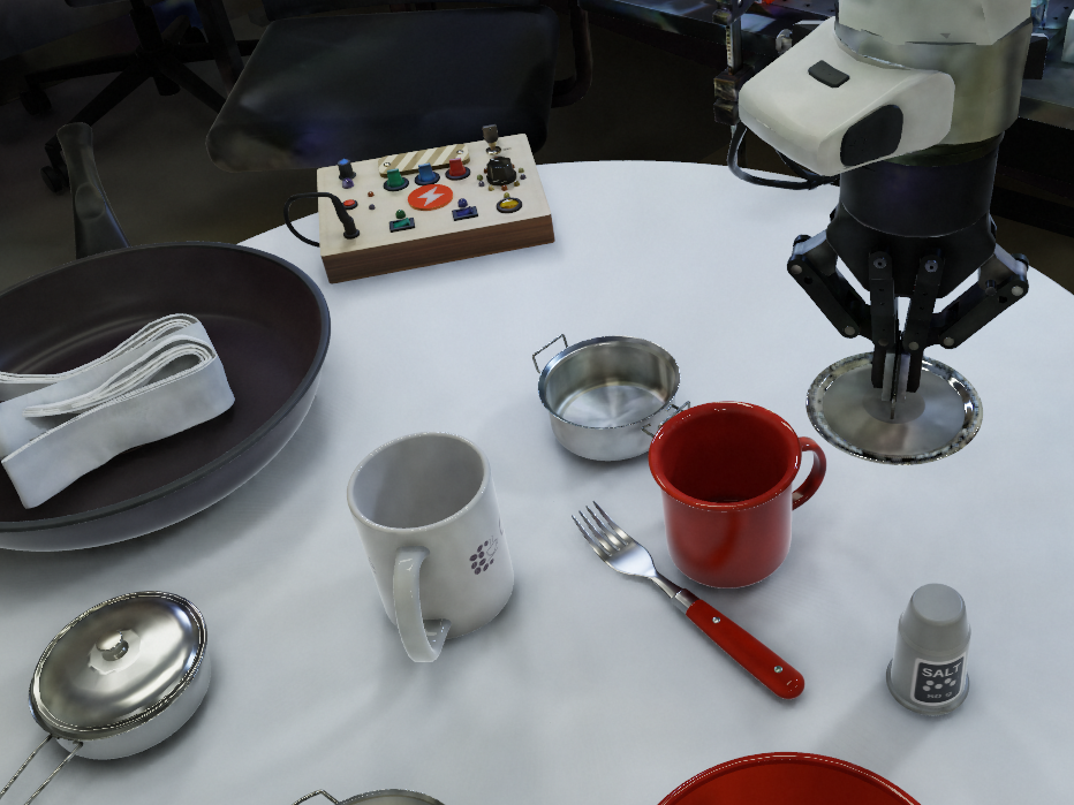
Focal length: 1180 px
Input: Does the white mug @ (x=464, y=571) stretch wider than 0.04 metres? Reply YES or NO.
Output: YES
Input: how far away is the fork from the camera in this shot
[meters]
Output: Close to 0.681 metres.
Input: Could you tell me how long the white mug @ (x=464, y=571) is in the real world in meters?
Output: Approximately 0.124 metres.
